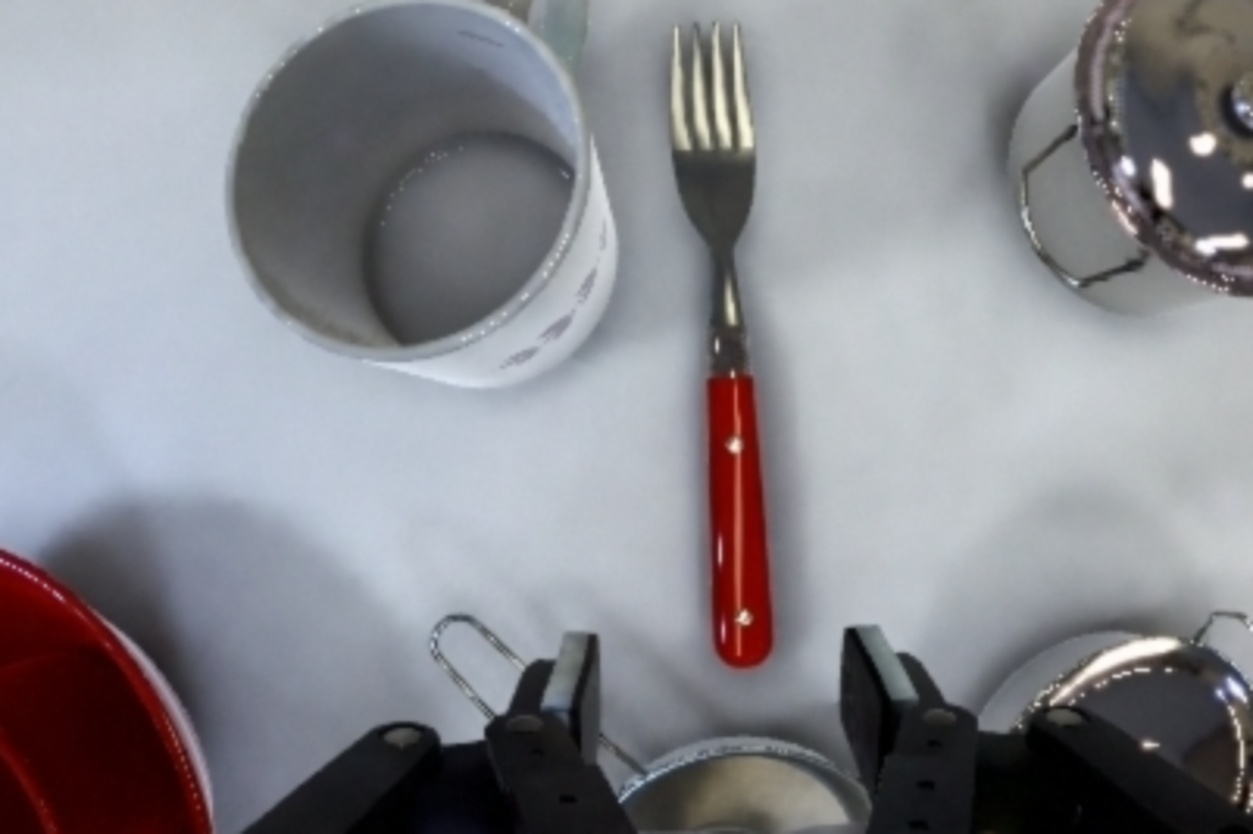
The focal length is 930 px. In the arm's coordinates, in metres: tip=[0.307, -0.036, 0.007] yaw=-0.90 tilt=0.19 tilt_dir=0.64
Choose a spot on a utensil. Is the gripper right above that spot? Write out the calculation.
Utensil: pixel (729, 417)
Spot straight below the gripper: (704, 592)
Error right in the image ≈ 0.007 m
Error up in the image ≈ 0.052 m
Image right, in the arm's axes = (cos(yaw), sin(yaw)) = (cos(-0.90), sin(-0.90)) = (0.622, -0.783)
Image up, in the arm's axes = (-sin(yaw), cos(yaw)) = (0.783, 0.622)
Move = error right × image right + error up × image up = 0.007 × (0.622, -0.783) + 0.052 × (0.783, 0.622) = (0.045, 0.027) m
Goal = tip + move = (0.307, -0.036) + (0.045, 0.027) = (0.352, -0.009) m
Length of the move = √(0.045² + 0.027²) = 0.052 m
Lined up (within 0.02 m)? 0.052 ≥ 0.02, so no
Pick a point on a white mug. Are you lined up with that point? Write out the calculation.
White mug: pixel (410, 182)
Spot straight below the gripper: (704, 592)
Error right in the image ≈ -0.091 m
Error up in the image ≈ 0.123 m
Image right, in the arm's axes = (cos(yaw), sin(yaw)) = (cos(-0.90), sin(-0.90)) = (0.622, -0.783)
Image up, in the arm's axes = (-sin(yaw), cos(yaw)) = (0.783, 0.622)
Move = error right × image right + error up × image up = -0.091 × (0.622, -0.783) + 0.123 × (0.783, 0.622) = (0.040, 0.148) m
Goal = tip + move = (0.307, -0.036) + (0.040, 0.148) = (0.347, 0.112) m
Length of the move = √(0.040² + 0.148²) = 0.153 m
Lined up (within 0.02 m)? 0.153 ≥ 0.02, so no
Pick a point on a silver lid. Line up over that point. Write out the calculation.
Silver lid: pixel (1192, 126)
Spot straight below the gripper: (704, 592)
Error right in the image ≈ 0.121 m
Error up in the image ≈ 0.121 m
Image right, in the arm's axes = (cos(yaw), sin(yaw)) = (cos(-0.90), sin(-0.90)) = (0.622, -0.783)
Image up, in the arm's axes = (-sin(yaw), cos(yaw)) = (0.783, 0.622)
Move = error right × image right + error up × image up = 0.121 × (0.622, -0.783) + 0.121 × (0.783, 0.622) = (0.170, -0.019) m
Goal = tip + move = (0.307, -0.036) + (0.170, -0.019) = (0.477, -0.055) m
Length of the move = √(0.170² + (-0.019)²) = 0.171 m
Lined up before the move (within 0.02 m)? 0.171 ≥ 0.02, so no
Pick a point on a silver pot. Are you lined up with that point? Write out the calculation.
Silver pot: pixel (1051, 173)
Spot straight below the gripper: (704, 592)
Error right in the image ≈ 0.098 m
Error up in the image ≈ 0.119 m
Image right, in the arm's axes = (cos(yaw), sin(yaw)) = (cos(-0.90), sin(-0.90)) = (0.622, -0.783)
Image up, in the arm's axes = (-sin(yaw), cos(yaw)) = (0.783, 0.622)
Move = error right × image right + error up × image up = 0.098 × (0.622, -0.783) + 0.119 × (0.783, 0.622) = (0.154, -0.003) m
Goal = tip + move = (0.307, -0.036) + (0.154, -0.003) = (0.461, -0.039) m
Length of the move = √(0.154² + (-0.003)²) = 0.154 m
Lined up (within 0.02 m)? 0.154 ≥ 0.02, so no
